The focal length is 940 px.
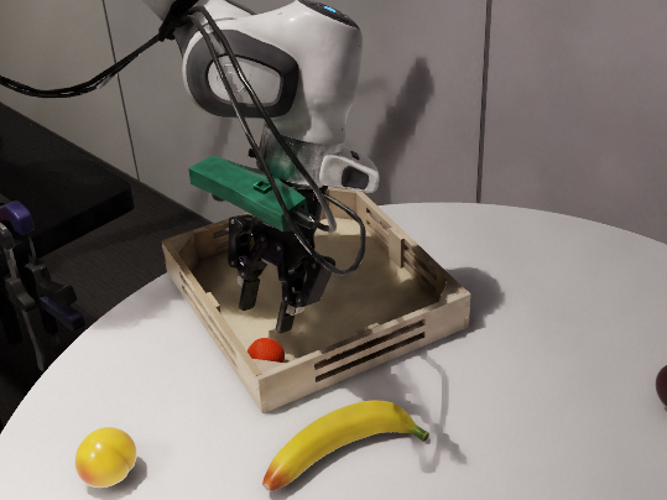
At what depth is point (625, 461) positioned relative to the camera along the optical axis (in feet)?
3.22

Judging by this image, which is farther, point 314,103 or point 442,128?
point 442,128

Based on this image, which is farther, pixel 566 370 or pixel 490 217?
pixel 490 217

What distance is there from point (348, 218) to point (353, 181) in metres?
0.35

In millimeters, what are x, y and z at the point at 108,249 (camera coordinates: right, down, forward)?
(-605, -2, 2566)

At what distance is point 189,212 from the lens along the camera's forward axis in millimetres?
2691

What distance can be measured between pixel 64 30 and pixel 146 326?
1756mm

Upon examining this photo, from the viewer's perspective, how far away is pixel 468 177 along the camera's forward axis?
1.84 meters

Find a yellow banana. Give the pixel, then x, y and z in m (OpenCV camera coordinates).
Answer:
(358,420), at (0.027, 0.180, 0.999)

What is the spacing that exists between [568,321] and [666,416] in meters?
0.18

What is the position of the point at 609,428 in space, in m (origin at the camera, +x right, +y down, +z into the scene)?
(0.301, 0.195, 1.016)

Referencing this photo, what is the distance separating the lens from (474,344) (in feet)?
3.71

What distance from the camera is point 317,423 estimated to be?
995mm

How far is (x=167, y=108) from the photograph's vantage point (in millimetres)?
2508

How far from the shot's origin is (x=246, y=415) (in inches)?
41.66

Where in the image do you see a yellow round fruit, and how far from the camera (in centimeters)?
(110, 465), 95.6 centimeters

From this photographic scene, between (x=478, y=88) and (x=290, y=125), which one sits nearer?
(x=290, y=125)

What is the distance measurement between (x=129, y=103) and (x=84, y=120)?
0.30 m

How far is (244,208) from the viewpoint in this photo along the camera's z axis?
935 millimetres
